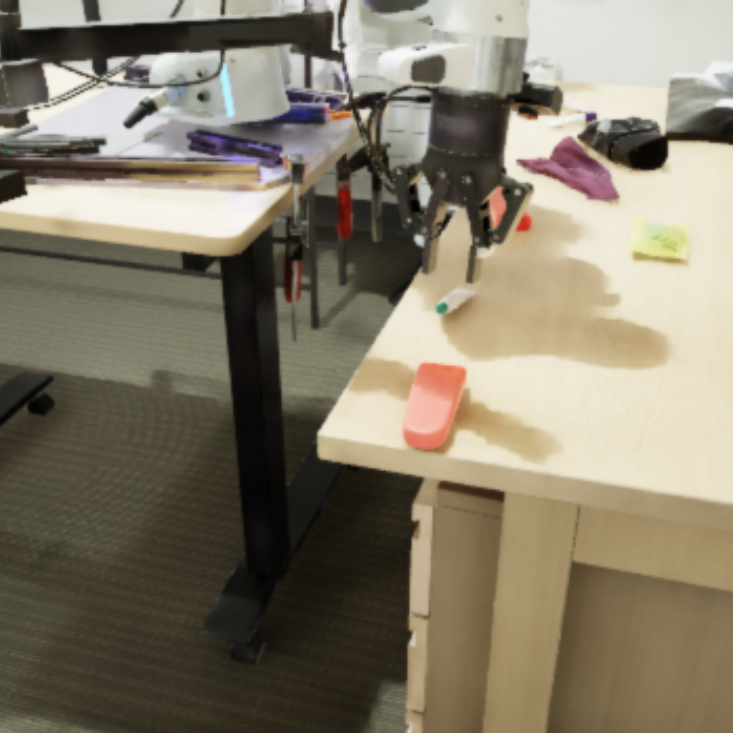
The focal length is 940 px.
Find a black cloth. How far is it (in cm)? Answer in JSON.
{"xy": [624, 150], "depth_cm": 128.7}
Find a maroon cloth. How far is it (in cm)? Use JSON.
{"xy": [580, 175], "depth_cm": 125.5}
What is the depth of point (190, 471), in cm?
200.2
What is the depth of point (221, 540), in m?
1.812
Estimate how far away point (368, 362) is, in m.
0.860
